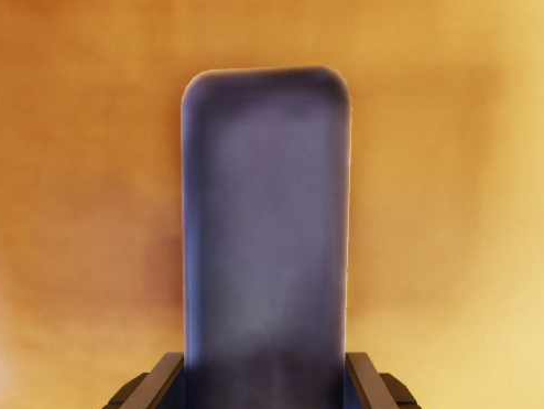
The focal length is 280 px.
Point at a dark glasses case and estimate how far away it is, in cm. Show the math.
Pixel: (254, 187)
Edges: (183, 323), (345, 323)
Span in the image = 345 - 183 = 162 px
True span ≈ 3.6 cm
Depth = focal length · true span / span in the image = 280 · 3.6 / 162 = 6.2 cm
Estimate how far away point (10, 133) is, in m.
0.097
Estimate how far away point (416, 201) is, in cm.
9.6
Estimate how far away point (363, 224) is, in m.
0.097
